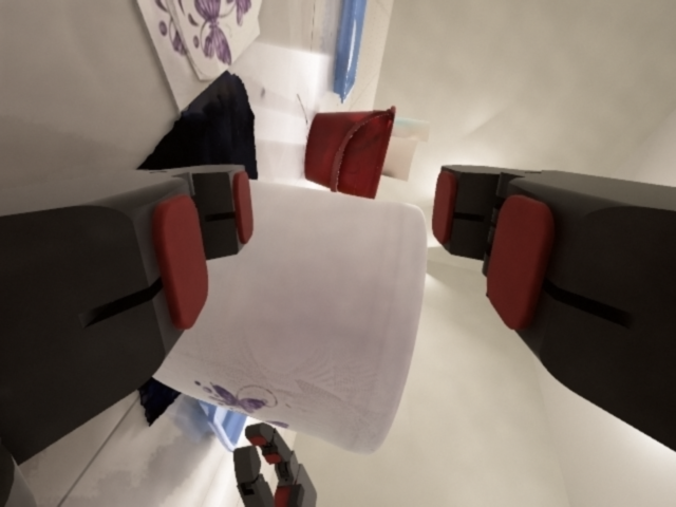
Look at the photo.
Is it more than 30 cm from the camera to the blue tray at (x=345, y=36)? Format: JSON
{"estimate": true}
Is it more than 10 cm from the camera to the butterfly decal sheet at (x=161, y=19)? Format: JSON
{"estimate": true}
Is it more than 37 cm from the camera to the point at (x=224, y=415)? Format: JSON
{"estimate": true}
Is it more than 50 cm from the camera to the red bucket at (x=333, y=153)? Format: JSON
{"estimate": true}
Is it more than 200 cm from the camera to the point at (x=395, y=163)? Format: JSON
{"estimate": false}
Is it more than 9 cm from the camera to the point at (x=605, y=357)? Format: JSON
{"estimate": false}
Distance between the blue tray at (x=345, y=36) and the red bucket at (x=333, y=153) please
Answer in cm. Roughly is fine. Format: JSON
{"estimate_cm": 33}
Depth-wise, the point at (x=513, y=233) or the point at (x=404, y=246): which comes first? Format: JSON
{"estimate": "point at (x=513, y=233)"}
